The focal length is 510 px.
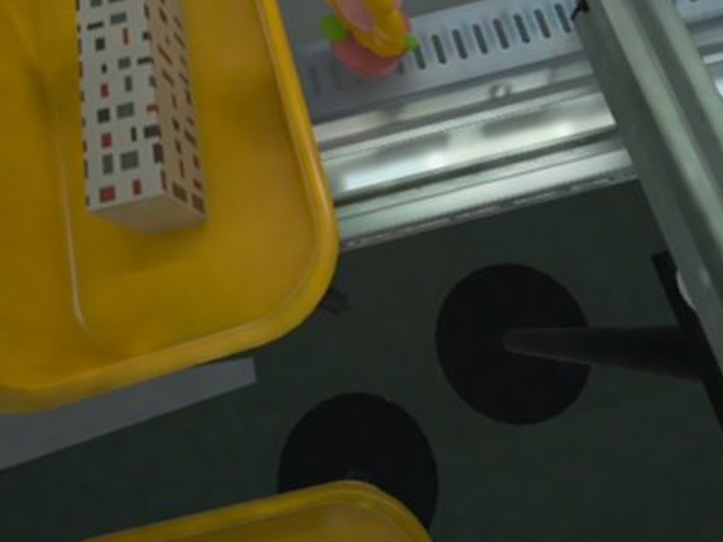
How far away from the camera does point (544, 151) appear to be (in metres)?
0.24

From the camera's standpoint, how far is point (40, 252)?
0.22 meters

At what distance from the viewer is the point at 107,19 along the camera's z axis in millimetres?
197

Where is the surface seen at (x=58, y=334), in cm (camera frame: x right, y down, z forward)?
(-12.7, 2.4, 22.1)

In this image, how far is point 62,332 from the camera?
0.732 feet

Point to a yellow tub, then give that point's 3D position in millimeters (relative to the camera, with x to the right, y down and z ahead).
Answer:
(28, 261), at (-139, -6, 214)

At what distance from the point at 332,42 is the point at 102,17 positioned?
0.10m

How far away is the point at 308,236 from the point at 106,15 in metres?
0.13

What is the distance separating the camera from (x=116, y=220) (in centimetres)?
20.6

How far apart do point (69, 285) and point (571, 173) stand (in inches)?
9.23

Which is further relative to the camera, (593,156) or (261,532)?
(261,532)

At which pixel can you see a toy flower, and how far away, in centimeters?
[386,38], 19.6 centimeters

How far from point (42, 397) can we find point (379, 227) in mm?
139

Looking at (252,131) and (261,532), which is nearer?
(252,131)

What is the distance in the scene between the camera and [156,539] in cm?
26.4

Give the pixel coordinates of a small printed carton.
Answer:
(122,98)

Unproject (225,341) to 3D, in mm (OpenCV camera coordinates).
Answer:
(-43, 20, 167)

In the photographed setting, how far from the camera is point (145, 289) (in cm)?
23.3

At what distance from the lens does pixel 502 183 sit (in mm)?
231

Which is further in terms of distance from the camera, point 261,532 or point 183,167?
point 261,532
